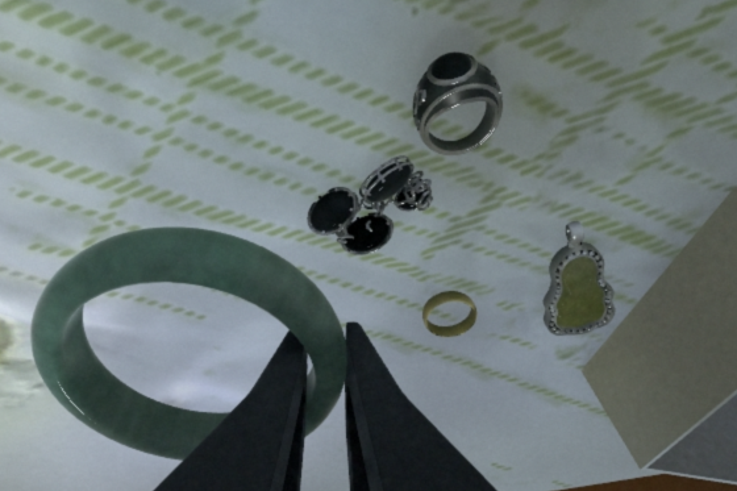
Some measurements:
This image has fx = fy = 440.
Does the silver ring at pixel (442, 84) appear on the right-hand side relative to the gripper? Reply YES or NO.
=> YES
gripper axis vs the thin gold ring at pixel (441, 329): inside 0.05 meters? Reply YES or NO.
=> NO
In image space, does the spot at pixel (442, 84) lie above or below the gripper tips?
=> above
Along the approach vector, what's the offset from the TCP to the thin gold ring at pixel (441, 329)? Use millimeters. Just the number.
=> 55
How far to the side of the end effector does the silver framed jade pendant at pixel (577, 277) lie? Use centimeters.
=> right 9.5
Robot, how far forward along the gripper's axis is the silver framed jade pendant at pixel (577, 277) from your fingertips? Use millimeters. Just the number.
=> 51
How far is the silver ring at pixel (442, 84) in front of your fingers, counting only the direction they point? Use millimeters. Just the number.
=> 42
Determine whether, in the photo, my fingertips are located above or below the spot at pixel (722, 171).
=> below
